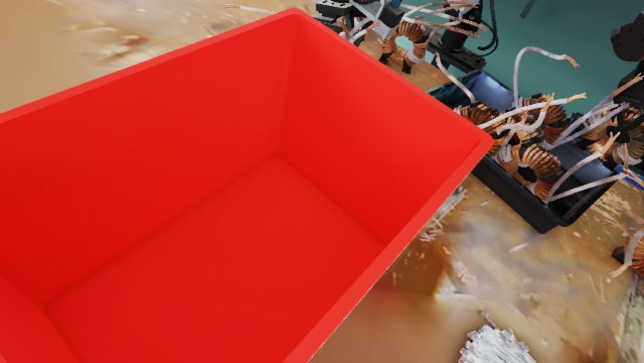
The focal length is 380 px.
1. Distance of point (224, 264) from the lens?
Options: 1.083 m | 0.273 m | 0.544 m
0.544 m
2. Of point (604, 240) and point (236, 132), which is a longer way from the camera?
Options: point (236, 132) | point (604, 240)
point (604, 240)
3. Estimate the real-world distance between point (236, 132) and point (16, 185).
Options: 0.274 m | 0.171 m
0.274 m
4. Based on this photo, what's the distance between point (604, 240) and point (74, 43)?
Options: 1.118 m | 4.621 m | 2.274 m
1.118 m
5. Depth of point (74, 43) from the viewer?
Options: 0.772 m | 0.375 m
0.772 m
